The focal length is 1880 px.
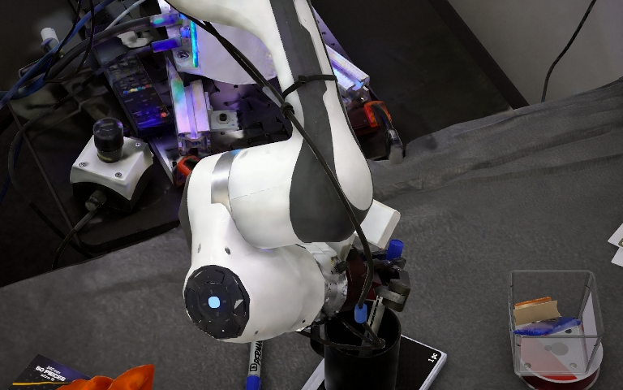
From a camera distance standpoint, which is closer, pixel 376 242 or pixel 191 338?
pixel 376 242

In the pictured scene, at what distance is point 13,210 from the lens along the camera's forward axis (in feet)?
10.930

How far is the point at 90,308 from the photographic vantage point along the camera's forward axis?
2206 millimetres

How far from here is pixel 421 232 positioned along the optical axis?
7.552 ft

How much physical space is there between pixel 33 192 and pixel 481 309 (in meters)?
1.351

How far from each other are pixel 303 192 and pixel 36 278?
652 millimetres

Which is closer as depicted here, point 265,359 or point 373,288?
point 373,288

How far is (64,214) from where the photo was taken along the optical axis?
91.56 inches

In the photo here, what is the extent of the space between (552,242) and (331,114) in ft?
2.164

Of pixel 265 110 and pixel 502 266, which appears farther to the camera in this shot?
pixel 265 110

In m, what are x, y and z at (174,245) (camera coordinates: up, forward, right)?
(-0.061, 2.276, -0.166)

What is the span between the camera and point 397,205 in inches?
91.86

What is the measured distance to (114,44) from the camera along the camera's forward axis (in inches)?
98.33

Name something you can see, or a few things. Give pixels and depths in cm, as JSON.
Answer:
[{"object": "stop button", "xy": [99, 169], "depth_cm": 229.1}, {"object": "black remote control", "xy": [128, 69], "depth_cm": 246.0}, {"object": "permanent marker", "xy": [252, 371], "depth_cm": 212.3}]

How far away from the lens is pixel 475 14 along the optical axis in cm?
351.4

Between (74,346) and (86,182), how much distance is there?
23.6 centimetres

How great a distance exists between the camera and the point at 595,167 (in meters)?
2.386

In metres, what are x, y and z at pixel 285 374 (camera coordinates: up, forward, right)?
(-0.204, 2.140, -0.029)
